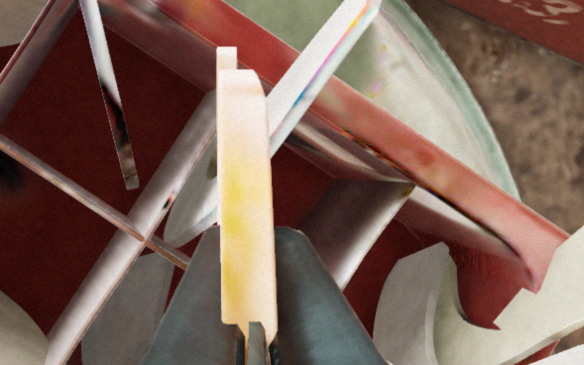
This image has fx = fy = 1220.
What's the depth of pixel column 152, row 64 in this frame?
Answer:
From where the picture was taken, pixel column 152, row 64 is about 447 millimeters away.
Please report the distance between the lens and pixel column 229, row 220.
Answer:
Pixel column 229, row 220 lies at roughly 87 millimeters from the camera.
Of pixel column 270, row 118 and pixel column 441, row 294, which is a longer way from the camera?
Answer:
Of pixel column 270, row 118 and pixel column 441, row 294, the more distant from the viewpoint is pixel column 441, row 294.
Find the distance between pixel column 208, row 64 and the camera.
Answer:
Pixel column 208, row 64 sits 383 millimeters from the camera.
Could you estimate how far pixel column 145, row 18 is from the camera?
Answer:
From the viewpoint of this photo, pixel column 145, row 18 is 371 millimeters away.
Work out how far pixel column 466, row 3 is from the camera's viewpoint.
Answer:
The range from the camera to pixel column 466, row 3 is 630 millimeters.
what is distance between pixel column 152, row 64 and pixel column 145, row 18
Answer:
The Euclidean distance from pixel column 152, row 64 to pixel column 145, row 18 measures 76 millimeters.
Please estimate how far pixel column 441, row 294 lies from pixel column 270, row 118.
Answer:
The actual distance between pixel column 441, row 294 and pixel column 270, row 118 is close to 132 millimeters.
